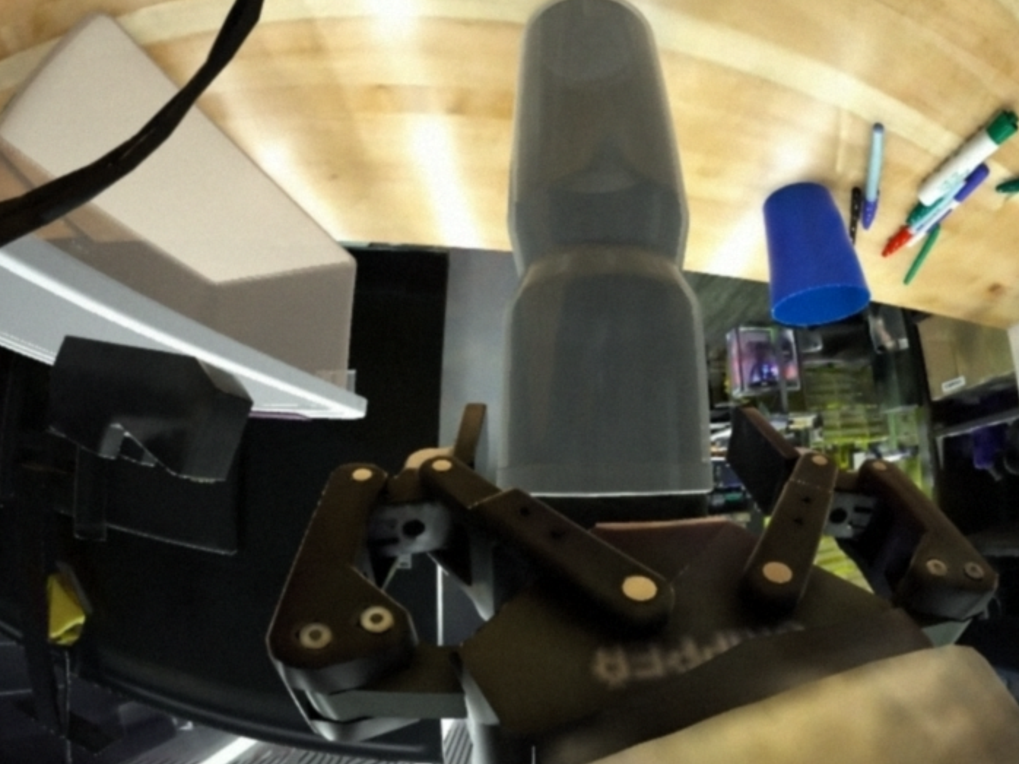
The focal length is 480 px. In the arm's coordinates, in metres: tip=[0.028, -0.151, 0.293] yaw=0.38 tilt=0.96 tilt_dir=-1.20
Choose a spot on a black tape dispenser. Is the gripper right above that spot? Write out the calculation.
Black tape dispenser: pixel (132, 406)
Spot straight below the gripper: (589, 54)
Error right in the image ≈ -0.261 m
Error up in the image ≈ -0.050 m
Image right, in the arm's axes = (cos(yaw), sin(yaw)) = (cos(0.38), sin(0.38)) = (0.929, 0.371)
Image up, in the arm's axes = (-sin(yaw), cos(yaw)) = (-0.371, 0.929)
Move = error right * image right + error up * image up = -0.261 * (0.929, 0.371) + (-0.050) * (-0.371, 0.929) = (-0.224, -0.143) m
Target = tip + move = (0.028, -0.151) + (-0.224, -0.143) = (-0.196, -0.294) m
Length of the move = sqrt((-0.224)^2 + (-0.143)^2) = 0.266 m
Lined up (within 0.02 m)? 0.266 >= 0.02, so no
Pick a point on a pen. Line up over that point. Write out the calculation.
Pen: pixel (875, 145)
Spot straight below the gripper: (589, 54)
Error right in the image ≈ 0.208 m
Error up in the image ≈ -0.023 m
Image right, in the arm's axes = (cos(yaw), sin(yaw)) = (cos(0.38), sin(0.38)) = (0.929, 0.371)
Image up, in the arm's axes = (-sin(yaw), cos(yaw)) = (-0.371, 0.929)
Move = error right * image right + error up * image up = 0.208 * (0.929, 0.371) + (-0.023) * (-0.371, 0.929) = (0.202, 0.056) m
Target = tip + move = (0.028, -0.151) + (0.202, 0.056) = (0.230, -0.095) m
Length of the move = sqrt(0.202^2 + 0.056^2) = 0.210 m
Lined up before the move (within 0.02 m)? 0.210 >= 0.02, so no
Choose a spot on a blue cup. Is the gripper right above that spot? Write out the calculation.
Blue cup: pixel (805, 235)
Spot straight below the gripper: (589, 54)
Error right in the image ≈ 0.170 m
Error up in the image ≈ -0.089 m
Image right, in the arm's axes = (cos(yaw), sin(yaw)) = (cos(0.38), sin(0.38)) = (0.929, 0.371)
Image up, in the arm's axes = (-sin(yaw), cos(yaw)) = (-0.371, 0.929)
Move = error right * image right + error up * image up = 0.170 * (0.929, 0.371) + (-0.089) * (-0.371, 0.929) = (0.191, -0.020) m
Target = tip + move = (0.028, -0.151) + (0.191, -0.020) = (0.219, -0.171) m
Length of the move = sqrt(0.191^2 + (-0.020)^2) = 0.192 m
Lined up (within 0.02 m)? 0.192 >= 0.02, so no
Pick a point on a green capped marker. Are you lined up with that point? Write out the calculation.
Green capped marker: pixel (927, 193)
Spot straight below the gripper: (589, 54)
Error right in the image ≈ 0.291 m
Error up in the image ≈ -0.051 m
Image right, in the arm's axes = (cos(yaw), sin(yaw)) = (cos(0.38), sin(0.38)) = (0.929, 0.371)
Image up, in the arm's axes = (-sin(yaw), cos(yaw)) = (-0.371, 0.929)
Move = error right * image right + error up * image up = 0.291 * (0.929, 0.371) + (-0.051) * (-0.371, 0.929) = (0.289, 0.061) m
Target = tip + move = (0.028, -0.151) + (0.289, 0.061) = (0.317, -0.090) m
Length of the move = sqrt(0.289^2 + 0.061^2) = 0.295 m
Lined up (within 0.02 m)? 0.295 >= 0.02, so no
